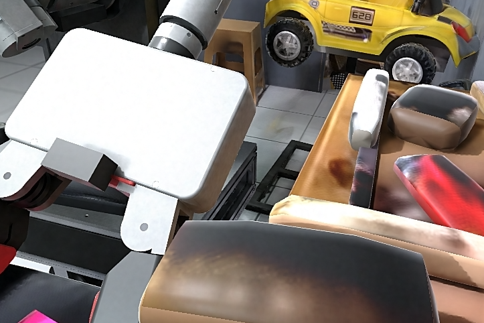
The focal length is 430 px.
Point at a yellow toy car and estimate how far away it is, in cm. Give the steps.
Pixel: (331, 24)
Opposite edges: (265, 14), (474, 29)
Size in pixels = √((474 - 265)² + (29 - 14)²) = 210 px
Real size ≈ 69.5 cm
Depth = focal length · real size / size in pixels = 430 · 69.5 / 210 = 142.3 cm
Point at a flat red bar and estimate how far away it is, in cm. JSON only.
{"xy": [446, 183], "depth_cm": 29.1}
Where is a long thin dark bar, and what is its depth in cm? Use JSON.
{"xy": [369, 160], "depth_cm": 33.2}
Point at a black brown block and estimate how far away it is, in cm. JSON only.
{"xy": [310, 282], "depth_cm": 16.6}
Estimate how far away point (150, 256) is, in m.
0.297
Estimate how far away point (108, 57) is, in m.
0.362
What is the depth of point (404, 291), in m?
0.168
